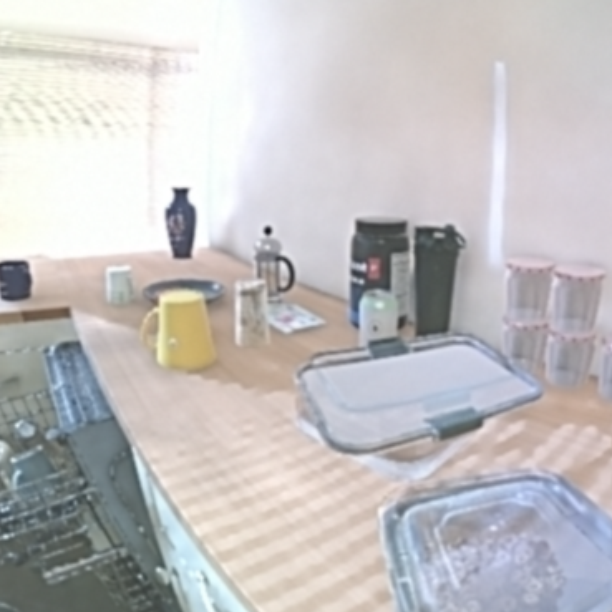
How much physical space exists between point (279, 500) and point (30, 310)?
0.844 m

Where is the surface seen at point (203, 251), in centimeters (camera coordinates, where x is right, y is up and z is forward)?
(-40.3, 20.1, 179.8)

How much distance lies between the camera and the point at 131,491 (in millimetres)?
803

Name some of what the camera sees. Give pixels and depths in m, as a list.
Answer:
- clear lid [347, 407]: 0.537 m
- dishwasher rack [58, 508]: 0.880 m
- black shaker bottle [432, 294]: 0.853 m
- jars [521, 301]: 0.695 m

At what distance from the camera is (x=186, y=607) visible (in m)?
0.764

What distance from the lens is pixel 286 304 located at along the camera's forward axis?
1.160 metres

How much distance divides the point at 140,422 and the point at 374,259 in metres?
0.536

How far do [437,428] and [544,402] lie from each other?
0.281 metres

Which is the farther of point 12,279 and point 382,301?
point 12,279

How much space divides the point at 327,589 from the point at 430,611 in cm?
16.4

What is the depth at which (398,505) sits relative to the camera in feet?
1.045

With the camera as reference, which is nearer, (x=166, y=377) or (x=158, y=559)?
(x=166, y=377)

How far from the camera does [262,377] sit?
0.779m

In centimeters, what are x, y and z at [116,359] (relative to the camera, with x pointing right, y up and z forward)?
(-34.4, -11.0, 81.5)

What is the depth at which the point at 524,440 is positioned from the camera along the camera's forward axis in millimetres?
554

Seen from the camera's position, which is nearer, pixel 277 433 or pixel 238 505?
pixel 238 505

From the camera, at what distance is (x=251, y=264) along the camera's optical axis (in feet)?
5.233

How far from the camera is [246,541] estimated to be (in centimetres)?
42.3
